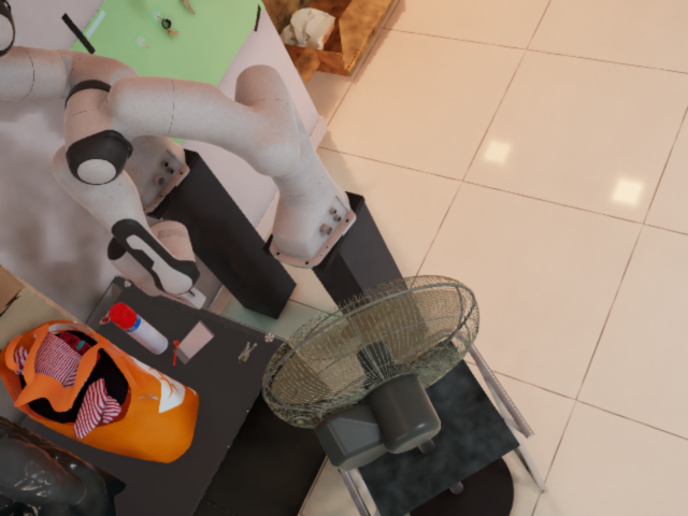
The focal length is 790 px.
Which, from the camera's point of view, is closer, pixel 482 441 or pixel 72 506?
pixel 72 506

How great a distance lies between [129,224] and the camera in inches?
62.93

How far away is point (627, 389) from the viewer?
217.6cm

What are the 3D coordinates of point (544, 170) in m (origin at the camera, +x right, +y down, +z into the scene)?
(0.664, -0.290, 2.606)

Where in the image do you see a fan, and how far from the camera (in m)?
(412, 318), 1.617 m

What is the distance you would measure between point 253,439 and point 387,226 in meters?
1.004

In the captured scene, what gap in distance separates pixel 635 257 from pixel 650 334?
254 mm

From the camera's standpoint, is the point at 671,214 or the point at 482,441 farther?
the point at 671,214

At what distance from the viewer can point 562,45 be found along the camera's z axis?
2.844 m

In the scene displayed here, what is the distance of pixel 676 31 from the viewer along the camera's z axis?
2723 millimetres

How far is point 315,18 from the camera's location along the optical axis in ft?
10.224

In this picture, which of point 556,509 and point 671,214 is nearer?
point 556,509

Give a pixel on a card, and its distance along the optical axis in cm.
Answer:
[199,331], 200.6 cm

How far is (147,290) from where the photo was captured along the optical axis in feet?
6.085

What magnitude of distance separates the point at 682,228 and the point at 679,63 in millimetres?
648

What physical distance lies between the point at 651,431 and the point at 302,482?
966 mm

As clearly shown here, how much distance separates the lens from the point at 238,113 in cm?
146.0

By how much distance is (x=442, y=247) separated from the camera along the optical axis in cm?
257.7

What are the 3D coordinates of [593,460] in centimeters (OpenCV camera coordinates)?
(67.0, 54.4, 211.0)
